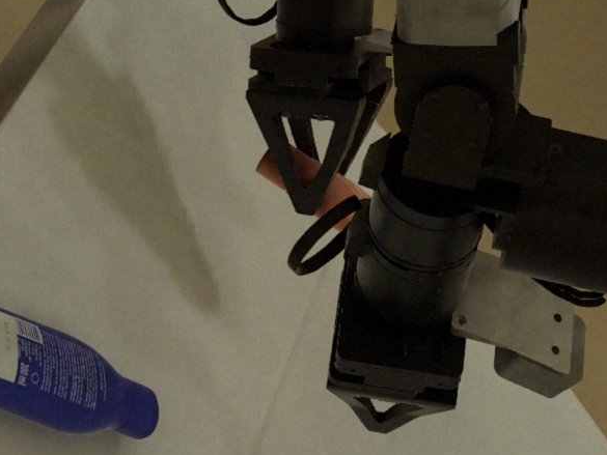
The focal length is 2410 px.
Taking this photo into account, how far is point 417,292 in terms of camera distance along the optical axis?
3.947 feet

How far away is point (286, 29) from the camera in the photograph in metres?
1.414

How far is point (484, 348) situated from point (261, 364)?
32.0cm

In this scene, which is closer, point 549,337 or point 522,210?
point 522,210

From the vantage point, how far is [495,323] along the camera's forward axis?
1.238m

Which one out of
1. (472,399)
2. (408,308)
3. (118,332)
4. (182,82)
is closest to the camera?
(408,308)

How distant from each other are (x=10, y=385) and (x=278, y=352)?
32.5 centimetres

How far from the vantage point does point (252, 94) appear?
1403 mm

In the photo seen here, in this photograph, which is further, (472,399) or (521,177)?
(472,399)

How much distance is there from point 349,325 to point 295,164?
8.55 inches

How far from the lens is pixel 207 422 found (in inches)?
55.80

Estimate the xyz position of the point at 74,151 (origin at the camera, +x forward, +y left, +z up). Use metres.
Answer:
(1.425, 0.136, 0.045)

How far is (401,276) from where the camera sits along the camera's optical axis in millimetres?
1195

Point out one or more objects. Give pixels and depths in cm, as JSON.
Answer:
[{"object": "blue bottle", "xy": [62, 379], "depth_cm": 125.6}]

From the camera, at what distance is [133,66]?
1.527 metres

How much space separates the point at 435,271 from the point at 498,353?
9.1 cm

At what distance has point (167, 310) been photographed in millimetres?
1435

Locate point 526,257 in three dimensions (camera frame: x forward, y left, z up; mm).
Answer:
(1162, -107, -14)
